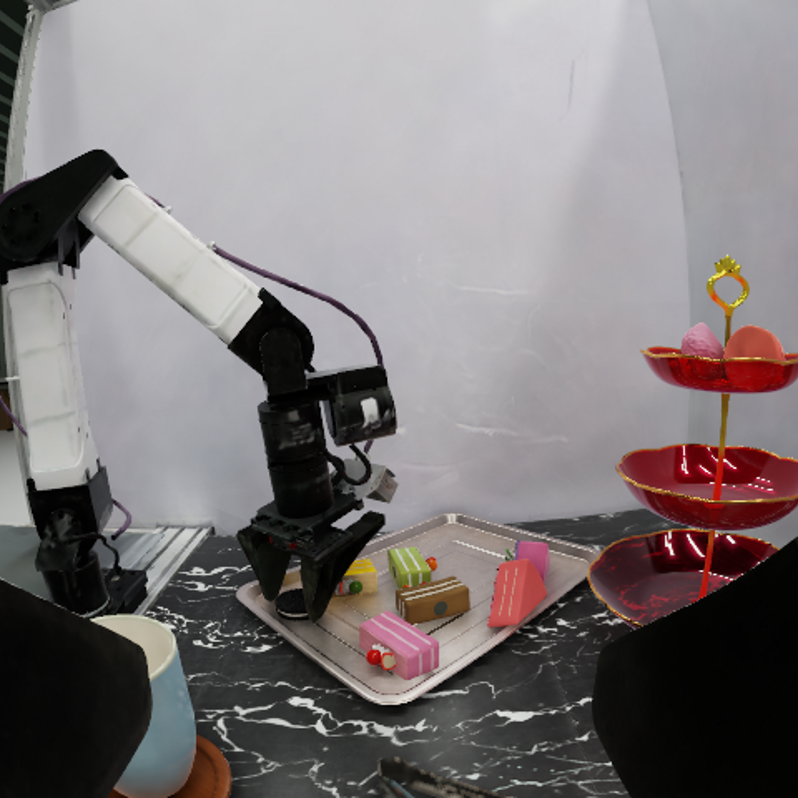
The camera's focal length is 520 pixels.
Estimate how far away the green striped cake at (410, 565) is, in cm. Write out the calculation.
Physical size ≈ 5.2 cm
Edges: (389, 569), (436, 562)
Apparent size = sqrt((436 - 389)^2 + (569 - 562)^2) = 48 px
Distance from the camera = focal length * physical size / apparent size = 520 * 5.2 / 48 = 56.3 cm
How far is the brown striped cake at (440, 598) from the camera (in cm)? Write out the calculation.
Physical size ≈ 7.1 cm
Edges: (395, 608), (468, 593)
Apparent size = sqrt((468 - 395)^2 + (608 - 593)^2) = 75 px
Distance from the camera = focal length * physical size / apparent size = 520 * 7.1 / 75 = 49.2 cm
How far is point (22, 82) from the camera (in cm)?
65.8
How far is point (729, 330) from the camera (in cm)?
38.5
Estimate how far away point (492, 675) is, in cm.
37.8
